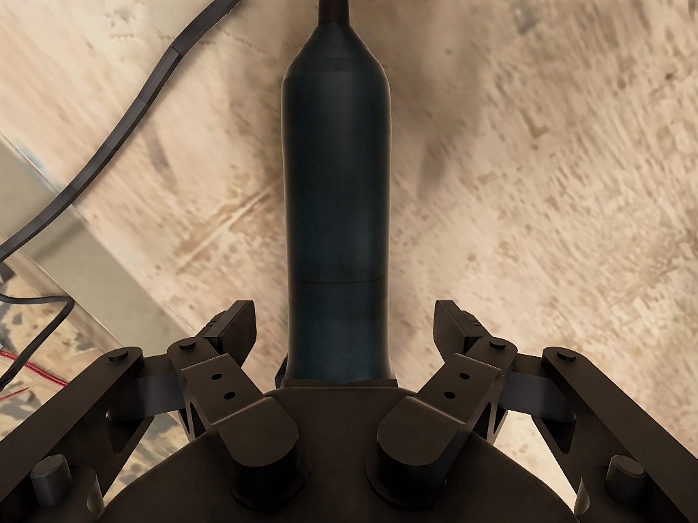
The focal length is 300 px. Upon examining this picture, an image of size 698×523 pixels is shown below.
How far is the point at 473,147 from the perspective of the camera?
0.19 m

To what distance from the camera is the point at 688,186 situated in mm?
198

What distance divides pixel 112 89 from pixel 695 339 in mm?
436

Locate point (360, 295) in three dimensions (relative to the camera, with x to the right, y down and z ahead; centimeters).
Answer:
(0.6, 1.7, 15.4)

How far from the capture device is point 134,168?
198 mm

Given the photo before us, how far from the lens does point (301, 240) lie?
0.15 m

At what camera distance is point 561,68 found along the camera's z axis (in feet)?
0.59

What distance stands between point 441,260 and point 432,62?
12.2 centimetres

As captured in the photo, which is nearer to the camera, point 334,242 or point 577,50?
point 334,242

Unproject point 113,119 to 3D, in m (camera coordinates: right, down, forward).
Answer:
(-0.147, -0.089, 0.190)

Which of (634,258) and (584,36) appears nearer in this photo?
(584,36)

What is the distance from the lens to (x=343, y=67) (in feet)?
0.44

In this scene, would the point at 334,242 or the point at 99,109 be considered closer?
the point at 334,242

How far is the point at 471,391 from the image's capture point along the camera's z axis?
70 mm

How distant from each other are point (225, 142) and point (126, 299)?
0.495 ft

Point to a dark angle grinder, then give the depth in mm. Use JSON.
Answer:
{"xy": [320, 123], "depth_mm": 137}

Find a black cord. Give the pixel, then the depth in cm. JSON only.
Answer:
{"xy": [172, 59], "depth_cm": 17.2}

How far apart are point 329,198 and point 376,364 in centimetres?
9.2

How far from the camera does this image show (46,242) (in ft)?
0.75
